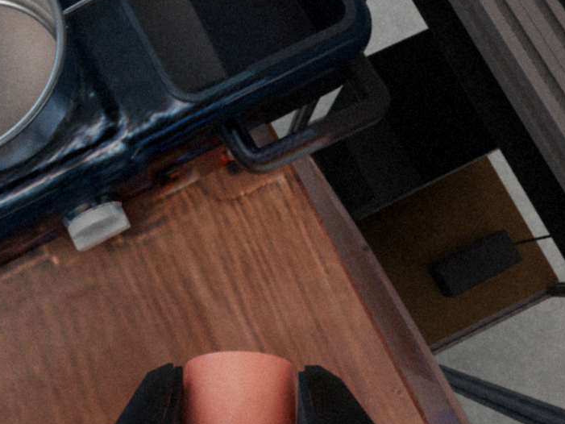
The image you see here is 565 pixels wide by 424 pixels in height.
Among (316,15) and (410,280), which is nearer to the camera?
(316,15)

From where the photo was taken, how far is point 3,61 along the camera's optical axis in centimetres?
18.0

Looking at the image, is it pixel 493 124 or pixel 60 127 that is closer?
pixel 60 127

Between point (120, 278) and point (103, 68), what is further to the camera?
point (120, 278)

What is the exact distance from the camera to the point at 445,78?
51.0 centimetres

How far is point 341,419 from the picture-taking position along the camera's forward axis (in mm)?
119

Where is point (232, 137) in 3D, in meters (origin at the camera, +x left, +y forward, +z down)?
(0.025, 0.207, -0.036)

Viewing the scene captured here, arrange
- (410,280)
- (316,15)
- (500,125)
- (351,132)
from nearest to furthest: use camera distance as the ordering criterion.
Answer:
(351,132) → (316,15) → (500,125) → (410,280)

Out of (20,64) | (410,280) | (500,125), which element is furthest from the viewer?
(410,280)

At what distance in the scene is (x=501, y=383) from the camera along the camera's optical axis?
93.9 cm

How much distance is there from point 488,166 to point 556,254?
323 millimetres

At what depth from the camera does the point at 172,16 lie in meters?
0.24

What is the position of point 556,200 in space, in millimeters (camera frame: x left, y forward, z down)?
(-159, 273, -7)

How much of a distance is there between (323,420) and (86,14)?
20.0 cm

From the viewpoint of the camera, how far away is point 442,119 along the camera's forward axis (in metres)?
0.50

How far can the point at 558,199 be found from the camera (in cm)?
27.3

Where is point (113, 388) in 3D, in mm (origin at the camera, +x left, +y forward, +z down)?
(85, 212, 88)

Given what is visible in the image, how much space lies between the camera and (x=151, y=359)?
0.22 metres

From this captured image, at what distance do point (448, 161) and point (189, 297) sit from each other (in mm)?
366

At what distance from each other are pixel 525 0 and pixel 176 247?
0.23m

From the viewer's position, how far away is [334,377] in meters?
0.14

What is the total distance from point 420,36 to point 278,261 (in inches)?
15.66

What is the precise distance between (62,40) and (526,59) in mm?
227
